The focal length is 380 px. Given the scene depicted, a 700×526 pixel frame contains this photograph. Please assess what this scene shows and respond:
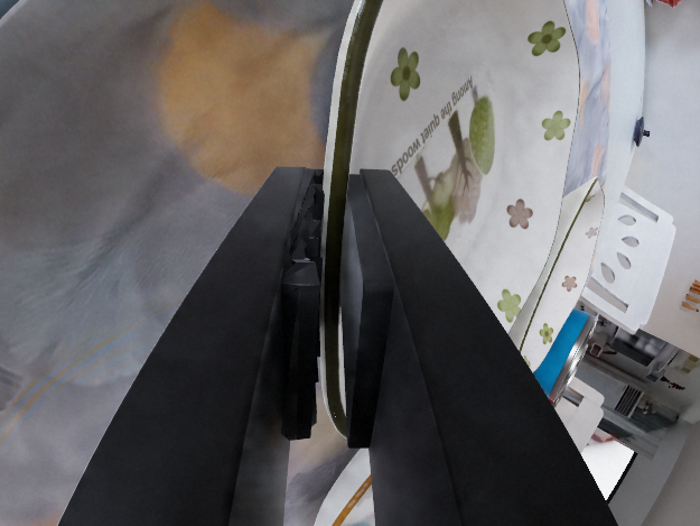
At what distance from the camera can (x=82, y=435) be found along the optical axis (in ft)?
0.286

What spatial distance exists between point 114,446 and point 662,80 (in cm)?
114.9

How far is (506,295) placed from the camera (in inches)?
7.85

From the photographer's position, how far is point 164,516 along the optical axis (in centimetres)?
1.4

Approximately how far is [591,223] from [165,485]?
417 millimetres

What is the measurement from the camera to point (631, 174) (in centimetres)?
98.9

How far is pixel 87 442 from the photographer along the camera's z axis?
0.089m

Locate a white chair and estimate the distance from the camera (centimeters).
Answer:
(653,252), 78.5 centimeters

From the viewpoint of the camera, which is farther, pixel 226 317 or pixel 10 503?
pixel 10 503

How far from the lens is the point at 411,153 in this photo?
12.4cm

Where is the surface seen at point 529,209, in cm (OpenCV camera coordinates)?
(10.3, -3.0, 20.3)

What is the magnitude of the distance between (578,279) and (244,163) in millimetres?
399

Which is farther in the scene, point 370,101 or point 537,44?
point 537,44

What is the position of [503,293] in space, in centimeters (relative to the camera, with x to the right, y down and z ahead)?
(8.4, 1.7, 19.9)

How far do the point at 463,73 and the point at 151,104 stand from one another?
114 millimetres

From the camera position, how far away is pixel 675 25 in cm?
53.0

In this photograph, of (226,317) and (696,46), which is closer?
(226,317)

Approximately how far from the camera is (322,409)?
0.164 meters
